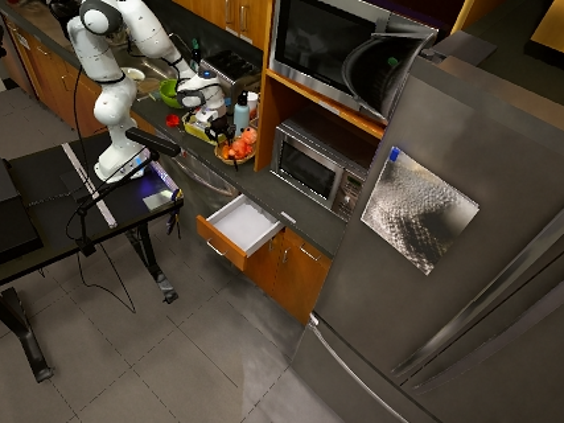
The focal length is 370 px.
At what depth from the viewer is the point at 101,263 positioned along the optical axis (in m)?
2.314

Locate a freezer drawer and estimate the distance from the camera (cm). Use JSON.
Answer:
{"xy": [328, 353], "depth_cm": 159.5}

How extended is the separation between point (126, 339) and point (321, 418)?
111.7 cm

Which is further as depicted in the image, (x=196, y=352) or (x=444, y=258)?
(x=196, y=352)

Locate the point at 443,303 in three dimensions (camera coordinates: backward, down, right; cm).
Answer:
(-96.4, 23.8, 41.8)

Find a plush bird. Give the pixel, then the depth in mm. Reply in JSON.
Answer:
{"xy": [238, 146], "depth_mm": 1717}

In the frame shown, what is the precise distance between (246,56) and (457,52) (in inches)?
61.46

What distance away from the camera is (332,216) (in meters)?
1.646

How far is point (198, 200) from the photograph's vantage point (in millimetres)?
2062

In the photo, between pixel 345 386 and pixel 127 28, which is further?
pixel 345 386

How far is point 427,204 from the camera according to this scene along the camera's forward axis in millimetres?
810

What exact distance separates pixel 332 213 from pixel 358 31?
785 millimetres

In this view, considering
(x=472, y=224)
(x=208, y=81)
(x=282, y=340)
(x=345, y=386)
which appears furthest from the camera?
(x=282, y=340)

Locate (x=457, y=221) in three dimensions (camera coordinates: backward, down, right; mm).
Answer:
(-766, 21, 363)

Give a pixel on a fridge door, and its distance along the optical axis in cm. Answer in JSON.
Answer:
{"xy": [495, 151], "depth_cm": 67.2}

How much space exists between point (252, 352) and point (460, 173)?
5.447ft

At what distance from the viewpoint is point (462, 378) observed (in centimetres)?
107.5

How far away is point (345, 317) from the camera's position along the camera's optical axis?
4.409ft

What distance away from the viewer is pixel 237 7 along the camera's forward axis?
1.552 metres

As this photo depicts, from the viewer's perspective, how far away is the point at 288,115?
1699mm

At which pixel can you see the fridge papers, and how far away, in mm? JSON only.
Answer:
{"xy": [439, 218], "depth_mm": 801}
